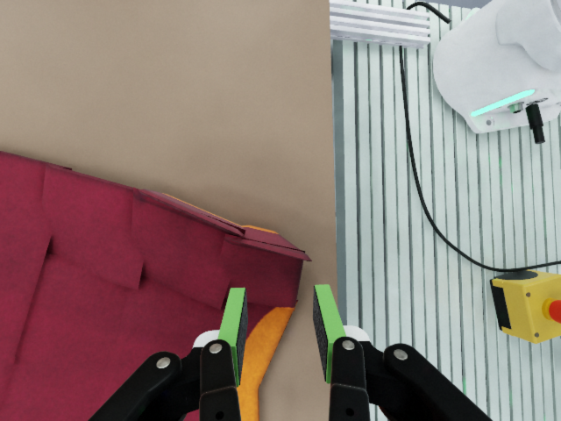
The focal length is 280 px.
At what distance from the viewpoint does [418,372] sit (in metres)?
0.10

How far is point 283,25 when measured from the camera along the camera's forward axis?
26.1 centimetres

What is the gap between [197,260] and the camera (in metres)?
0.20

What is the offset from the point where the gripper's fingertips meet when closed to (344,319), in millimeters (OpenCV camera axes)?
(89, 99, 228)

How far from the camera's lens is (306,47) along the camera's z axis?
0.26 m

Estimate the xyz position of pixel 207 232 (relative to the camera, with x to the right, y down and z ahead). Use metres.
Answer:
(-0.049, 0.015, 0.188)

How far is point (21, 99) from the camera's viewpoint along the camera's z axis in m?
0.22

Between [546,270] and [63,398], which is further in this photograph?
[546,270]

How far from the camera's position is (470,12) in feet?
1.36

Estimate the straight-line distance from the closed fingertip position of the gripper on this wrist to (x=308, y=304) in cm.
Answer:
10.0

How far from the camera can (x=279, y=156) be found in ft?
0.83

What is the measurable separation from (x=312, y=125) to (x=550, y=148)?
45.6 centimetres

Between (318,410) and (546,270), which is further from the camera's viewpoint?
(546,270)

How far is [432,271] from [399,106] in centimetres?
24.6

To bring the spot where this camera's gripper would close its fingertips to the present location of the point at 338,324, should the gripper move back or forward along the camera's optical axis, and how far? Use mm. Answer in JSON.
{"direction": "back", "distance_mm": 34}

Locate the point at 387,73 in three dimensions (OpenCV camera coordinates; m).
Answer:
(0.158, -0.202, 0.410)

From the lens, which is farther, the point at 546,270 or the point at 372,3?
the point at 546,270

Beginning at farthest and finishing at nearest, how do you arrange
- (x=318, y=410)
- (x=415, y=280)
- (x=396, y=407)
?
(x=415, y=280) > (x=318, y=410) > (x=396, y=407)

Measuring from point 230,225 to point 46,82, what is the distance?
7.55 inches

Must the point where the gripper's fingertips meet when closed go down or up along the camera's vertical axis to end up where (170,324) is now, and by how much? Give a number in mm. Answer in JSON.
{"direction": "down", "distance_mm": 38}

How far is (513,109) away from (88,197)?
0.51 meters

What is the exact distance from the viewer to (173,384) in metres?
0.10

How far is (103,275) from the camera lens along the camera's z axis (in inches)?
8.34

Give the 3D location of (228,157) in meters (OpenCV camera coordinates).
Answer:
(-0.046, -0.046, 0.244)

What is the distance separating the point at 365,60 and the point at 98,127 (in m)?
0.36

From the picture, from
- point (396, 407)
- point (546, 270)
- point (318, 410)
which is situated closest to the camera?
point (396, 407)

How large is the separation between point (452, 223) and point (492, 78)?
0.20 meters
